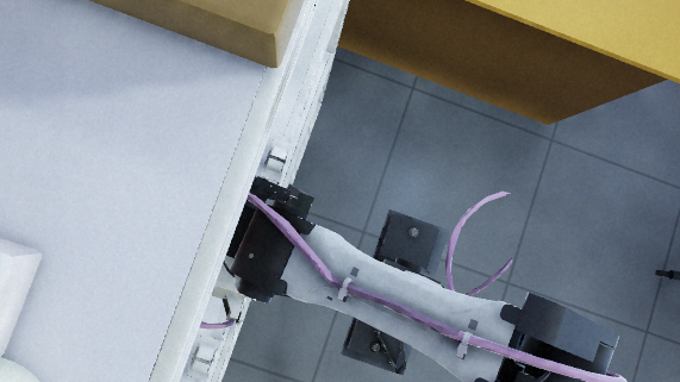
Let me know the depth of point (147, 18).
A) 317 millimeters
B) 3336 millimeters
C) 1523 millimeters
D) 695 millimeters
A)
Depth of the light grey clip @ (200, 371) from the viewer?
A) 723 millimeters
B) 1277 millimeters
A)
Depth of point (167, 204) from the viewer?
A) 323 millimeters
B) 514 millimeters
A)
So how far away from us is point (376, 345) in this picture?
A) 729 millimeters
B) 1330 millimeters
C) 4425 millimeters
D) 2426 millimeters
A)
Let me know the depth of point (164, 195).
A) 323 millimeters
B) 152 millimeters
A)
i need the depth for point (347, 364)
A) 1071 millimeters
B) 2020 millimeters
B)
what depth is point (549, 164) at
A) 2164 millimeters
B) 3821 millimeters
A)
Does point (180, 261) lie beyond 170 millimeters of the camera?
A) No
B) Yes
B)
